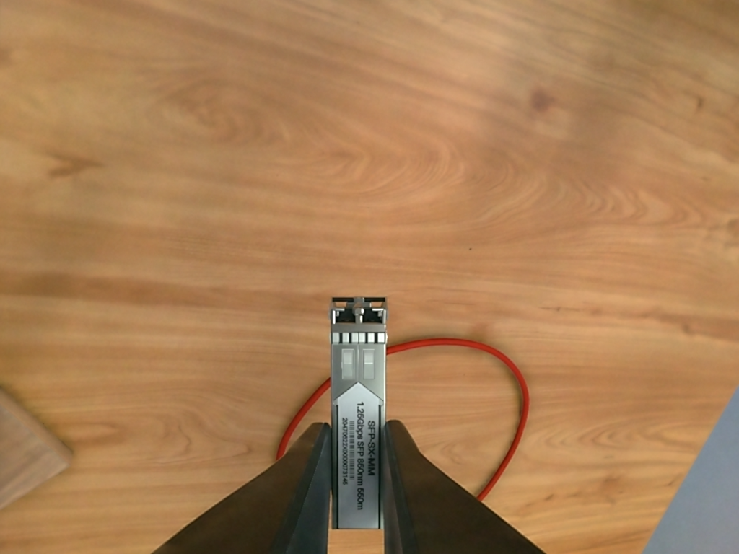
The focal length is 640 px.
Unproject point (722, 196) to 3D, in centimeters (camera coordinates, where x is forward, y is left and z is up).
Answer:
(48.2, -26.8, 6.1)

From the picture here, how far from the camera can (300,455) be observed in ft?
0.439

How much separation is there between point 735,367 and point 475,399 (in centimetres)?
28.6

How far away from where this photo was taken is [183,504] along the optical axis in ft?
1.365

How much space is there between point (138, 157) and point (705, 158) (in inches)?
15.15

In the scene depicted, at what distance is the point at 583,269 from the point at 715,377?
232 millimetres

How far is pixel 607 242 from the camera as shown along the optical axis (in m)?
0.457

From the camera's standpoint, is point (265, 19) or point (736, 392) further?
point (736, 392)

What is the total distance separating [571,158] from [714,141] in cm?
12.5

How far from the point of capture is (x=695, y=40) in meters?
0.407

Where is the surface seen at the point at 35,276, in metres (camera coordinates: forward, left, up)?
(0.316, 0.166, 0.000)

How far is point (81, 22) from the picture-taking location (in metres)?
0.276

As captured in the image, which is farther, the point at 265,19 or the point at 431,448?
the point at 431,448

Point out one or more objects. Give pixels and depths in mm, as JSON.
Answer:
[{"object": "transceiver module", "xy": [365, 495], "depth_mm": 154}, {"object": "red cable", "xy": [525, 402], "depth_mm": 489}]

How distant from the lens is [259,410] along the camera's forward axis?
1.330 ft

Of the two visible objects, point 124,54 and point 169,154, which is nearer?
point 124,54

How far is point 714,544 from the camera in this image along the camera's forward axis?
68.6cm

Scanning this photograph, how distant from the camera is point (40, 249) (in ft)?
1.021
